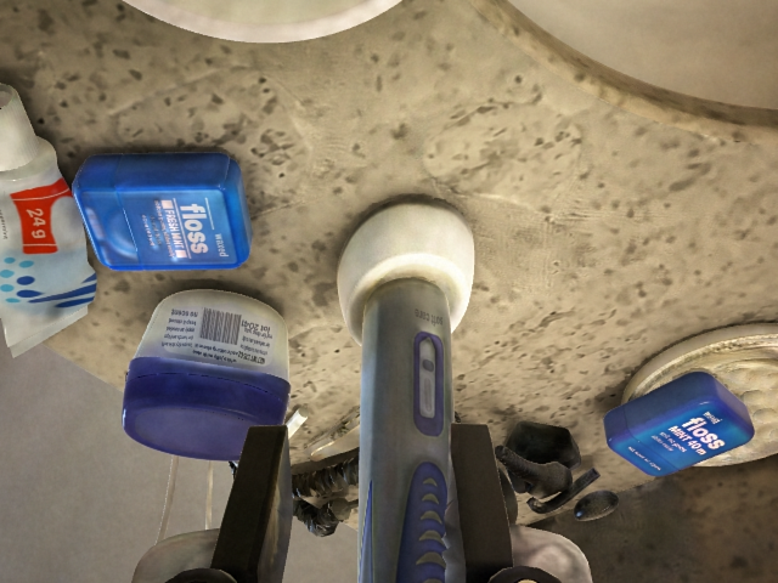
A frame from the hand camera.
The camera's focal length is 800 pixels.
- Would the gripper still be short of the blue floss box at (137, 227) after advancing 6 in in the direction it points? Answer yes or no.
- no
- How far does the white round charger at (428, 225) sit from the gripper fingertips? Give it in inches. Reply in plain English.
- Estimated at 4.8 in.
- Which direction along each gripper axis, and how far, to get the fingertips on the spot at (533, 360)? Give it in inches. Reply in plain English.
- Using the gripper's own axes, the move from the fingertips to the spot at (533, 360) is 2.5 in right, 2.9 in down and 6.5 in forward.
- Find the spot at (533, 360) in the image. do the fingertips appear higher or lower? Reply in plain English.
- The fingertips are lower in the image.
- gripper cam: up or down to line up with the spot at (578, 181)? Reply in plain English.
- Up.
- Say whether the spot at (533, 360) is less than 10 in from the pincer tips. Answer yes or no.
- yes
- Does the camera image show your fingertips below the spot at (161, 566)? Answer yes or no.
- No.
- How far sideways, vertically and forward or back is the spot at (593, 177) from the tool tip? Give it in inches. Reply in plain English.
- 2.8 in right, 0.6 in up and 5.2 in forward to get there.
